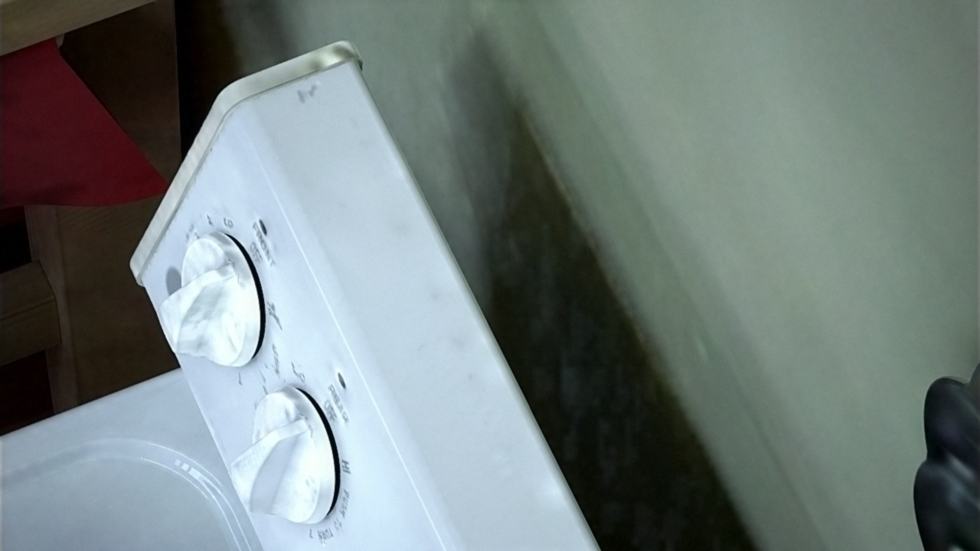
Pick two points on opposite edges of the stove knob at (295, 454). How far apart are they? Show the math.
Real span ≈ 3.4 cm
Edge pixels: (251, 445), (339, 464)
Apparent span = √((339 − 251)² + (464 − 445)²) = 90 px
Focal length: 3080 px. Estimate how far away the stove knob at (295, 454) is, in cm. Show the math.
Depth = focal length × real span / apparent span = 3080 × 3.4 / 90 = 116.4 cm
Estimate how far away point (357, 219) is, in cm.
116.2
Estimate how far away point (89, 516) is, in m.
1.362
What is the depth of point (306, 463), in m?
1.164
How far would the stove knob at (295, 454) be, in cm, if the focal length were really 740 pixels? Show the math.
Depth = focal length × real span / apparent span = 740 × 3.4 / 90 = 28.0 cm
